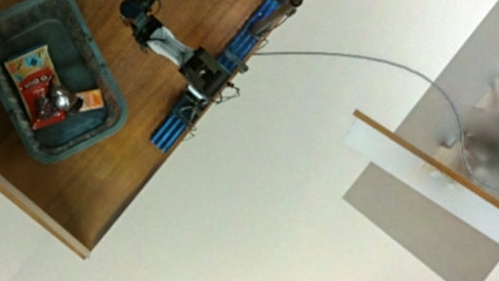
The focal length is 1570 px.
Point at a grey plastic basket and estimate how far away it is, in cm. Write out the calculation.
Pixel: (68, 71)
Endpoints: (14, 5), (87, 147)
Apparent size = √((87 − 14)² + (147 − 5)²) = 160 px
Real size ≈ 43.8 cm
Depth = focal length × real size / apparent size = 1570 × 43.8 / 160 = 429.8 cm
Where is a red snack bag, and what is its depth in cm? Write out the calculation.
Pixel: (41, 105)
Endpoints: (33, 73), (50, 123)
Apparent size = √((50 − 33)² + (123 − 73)²) = 53 px
Real size ≈ 15.3 cm
Depth = focal length × real size / apparent size = 1570 × 15.3 / 53 = 453.2 cm
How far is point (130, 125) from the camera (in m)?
4.555
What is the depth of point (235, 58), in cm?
453.3
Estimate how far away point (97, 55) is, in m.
4.292
